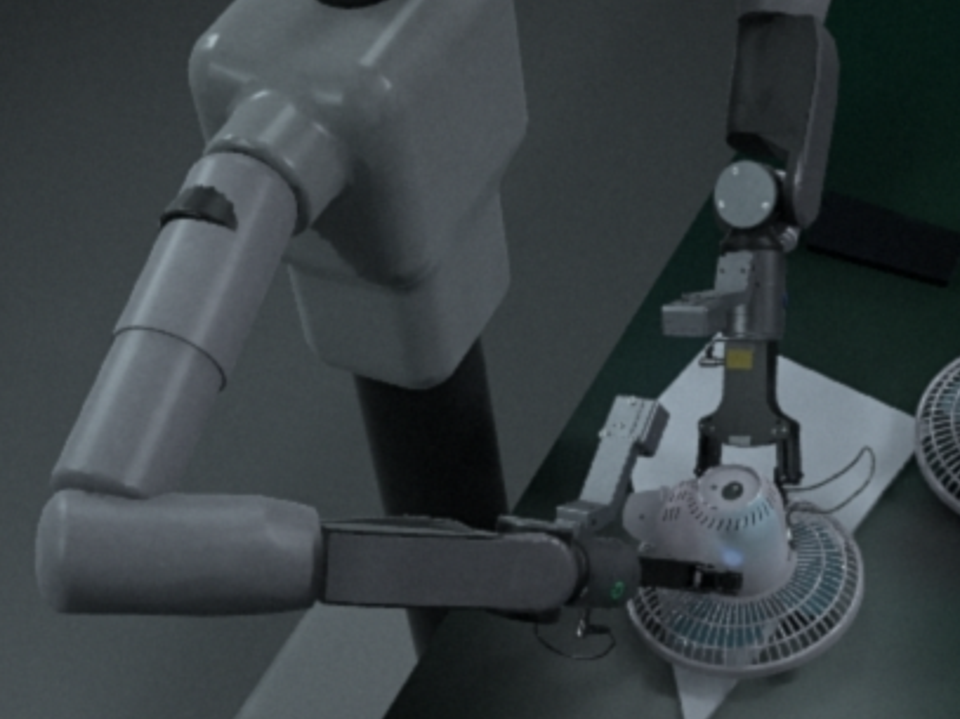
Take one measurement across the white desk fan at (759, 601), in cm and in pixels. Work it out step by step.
Real size ≈ 18.4 cm
Edge pixels: (743, 464), (768, 676)
Size in pixels = √((768 − 743)² + (676 − 464)²) = 213 px
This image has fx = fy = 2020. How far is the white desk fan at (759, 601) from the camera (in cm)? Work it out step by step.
Depth = focal length × real size / size in pixels = 2020 × 18.4 / 213 = 174.5 cm
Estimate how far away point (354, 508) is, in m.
2.974
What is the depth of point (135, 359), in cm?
144.8
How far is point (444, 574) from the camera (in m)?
1.455
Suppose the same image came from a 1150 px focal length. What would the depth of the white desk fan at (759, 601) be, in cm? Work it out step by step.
Depth = focal length × real size / size in pixels = 1150 × 18.4 / 213 = 99.3 cm
